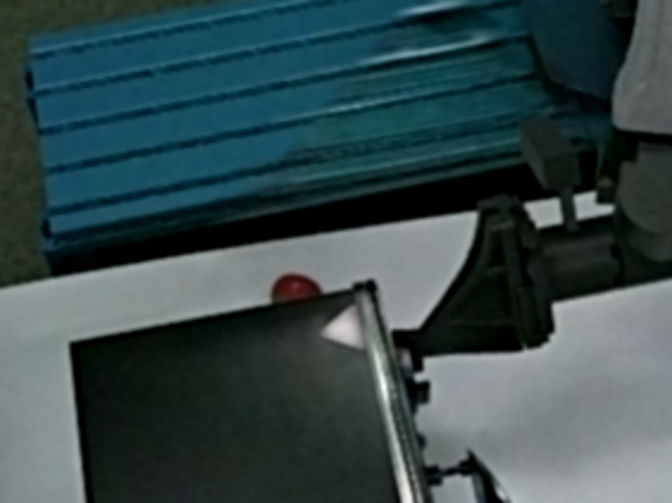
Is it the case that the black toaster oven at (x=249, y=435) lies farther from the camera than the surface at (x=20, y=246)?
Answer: No
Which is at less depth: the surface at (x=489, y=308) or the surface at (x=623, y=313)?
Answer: The surface at (x=489, y=308) is closer to the camera.
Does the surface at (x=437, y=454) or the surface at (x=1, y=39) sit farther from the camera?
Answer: The surface at (x=1, y=39).
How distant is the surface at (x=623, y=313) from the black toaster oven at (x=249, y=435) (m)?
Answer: Roughly 0.41 metres.
